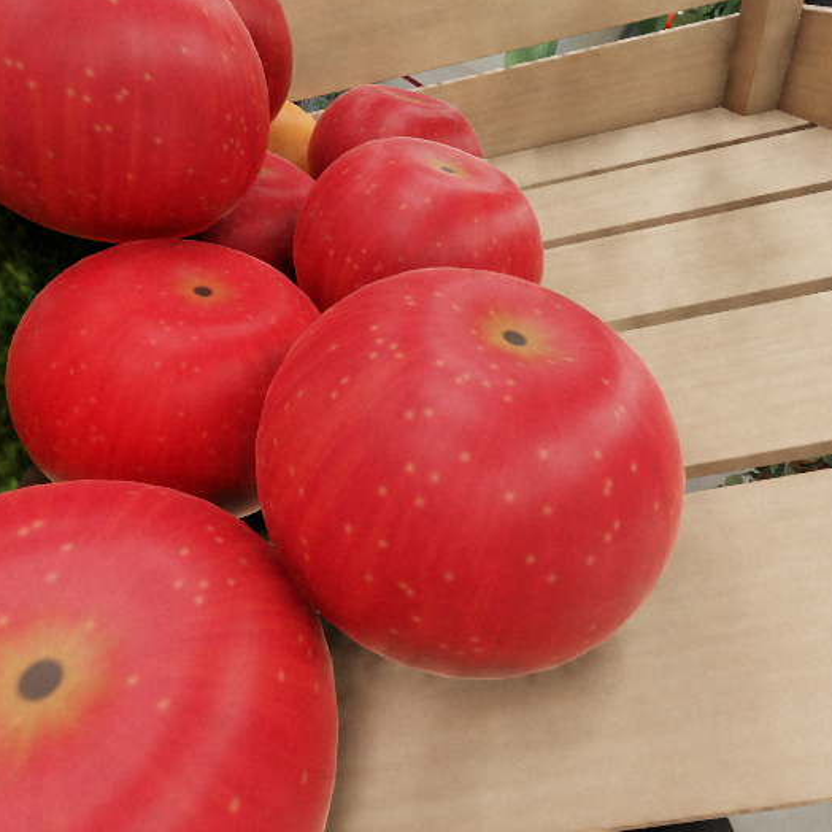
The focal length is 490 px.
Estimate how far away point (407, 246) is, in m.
0.138
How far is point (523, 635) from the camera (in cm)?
7.4
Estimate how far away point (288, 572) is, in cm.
9.3
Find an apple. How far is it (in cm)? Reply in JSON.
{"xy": [445, 520], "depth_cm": 7.0}
